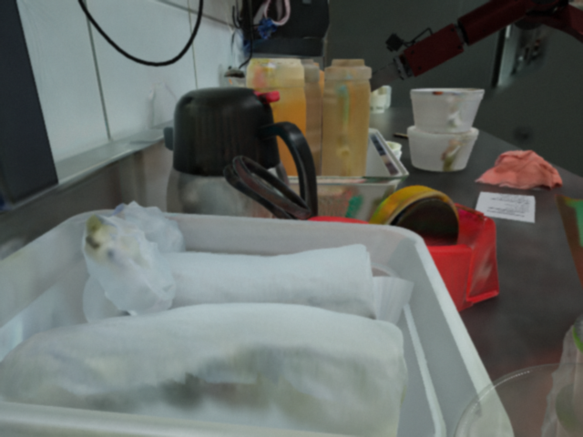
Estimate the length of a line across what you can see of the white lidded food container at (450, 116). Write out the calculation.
Actual size: about 7.3 cm
Edges: (446, 132), (447, 95)
Apparent size = sqrt((447 - 446)^2 + (132 - 95)^2) = 37 px
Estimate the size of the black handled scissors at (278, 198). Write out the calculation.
Actual size: about 7.5 cm
Edges: (230, 164), (306, 218)
Apparent size = sqrt((306 - 230)^2 + (218 - 164)^2) = 93 px
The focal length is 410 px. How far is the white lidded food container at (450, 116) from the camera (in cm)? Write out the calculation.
Distance from the camera = focal length * actual size / apparent size = 410 * 7.3 / 37 = 80.9 cm
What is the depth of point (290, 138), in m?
0.34
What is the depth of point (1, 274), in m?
0.20
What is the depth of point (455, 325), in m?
0.16
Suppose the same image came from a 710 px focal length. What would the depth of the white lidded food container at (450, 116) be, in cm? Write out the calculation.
Distance from the camera = focal length * actual size / apparent size = 710 * 7.3 / 37 = 140.1 cm
